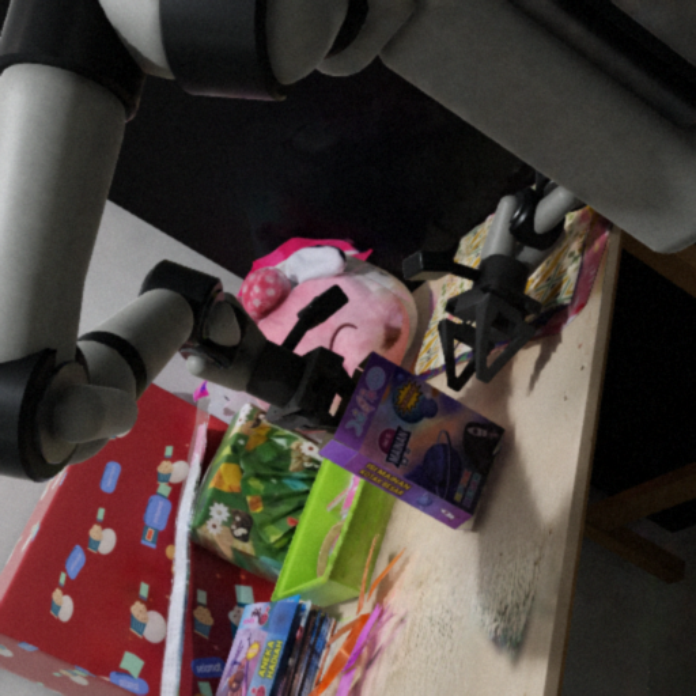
Operator: Determine the additional camera distance of the surface at x=328, y=190 over the pink wrapping paper @ x=600, y=229.
Robot: Roughly 35.8 cm.
Operator: How much distance separates the camera from the long white strip @ x=169, y=664?
Robot: Roughly 115.1 cm.
Operator: i need the depth for the purple printed cardboard box @ x=386, y=422
Robot: Roughly 96.7 cm.
Operator: Can you tell me which is farther away, the surface at x=423, y=384 or the surface at x=384, y=503?
Robot: The surface at x=384, y=503.
